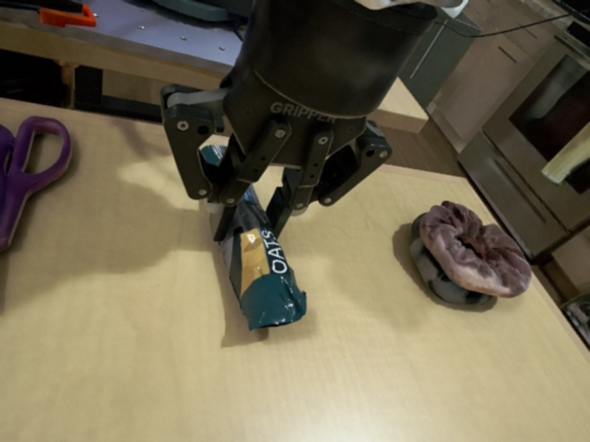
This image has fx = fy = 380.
(1) I'd like to know how much farther the surface at <551, 157> is than the snack bar wrapper at <247, 260> from where the camera is. Tell me briefly.
Solution: Approximately 156.2 centimeters.
(2) Please identify which of the mauve scrunchie at <509, 278> and the surface at <344, 181> is nearest the camera. Tell me briefly.
Solution: the surface at <344, 181>
(3) the depth at the purple scissors at <10, 212>? Tell me briefly.
Solution: Somewhere near 22.0 centimeters.
(4) Which one is deeper in the image, the surface at <296, 168> or the surface at <103, 35>? Answer in a sentence.
Solution: The surface at <103, 35> sits farther back.
